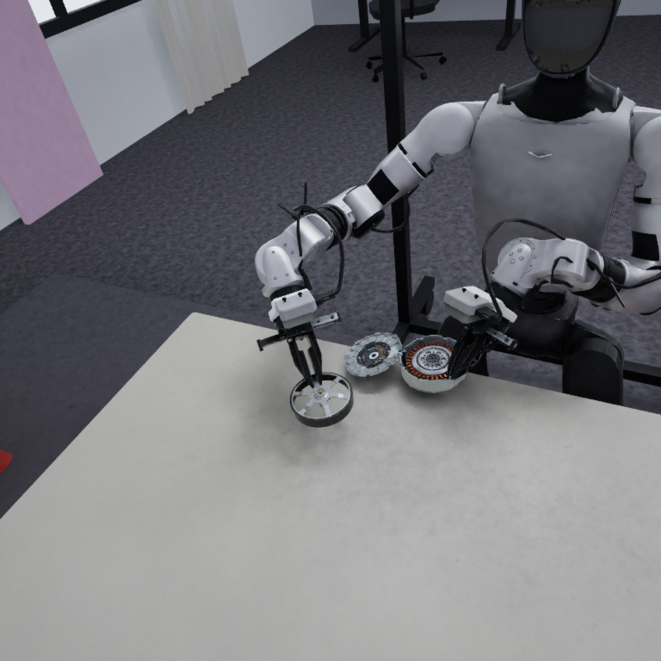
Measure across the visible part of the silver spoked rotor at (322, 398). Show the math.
Physical size ≈ 8.4 cm
Opposite edges: (291, 409), (351, 389)
Apparent size = √((351 − 291)² + (409 − 389)²) = 63 px
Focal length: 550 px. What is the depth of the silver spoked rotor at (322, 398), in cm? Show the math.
Distance from the camera = focal length × physical size ÷ apparent size = 550 × 8.4 ÷ 63 = 73.3 cm
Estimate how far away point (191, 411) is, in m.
0.83
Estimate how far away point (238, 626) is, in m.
0.59
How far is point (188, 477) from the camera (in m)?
0.74
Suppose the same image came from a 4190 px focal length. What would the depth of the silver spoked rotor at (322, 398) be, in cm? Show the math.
Distance from the camera = focal length × physical size ÷ apparent size = 4190 × 8.4 ÷ 63 = 558.7 cm
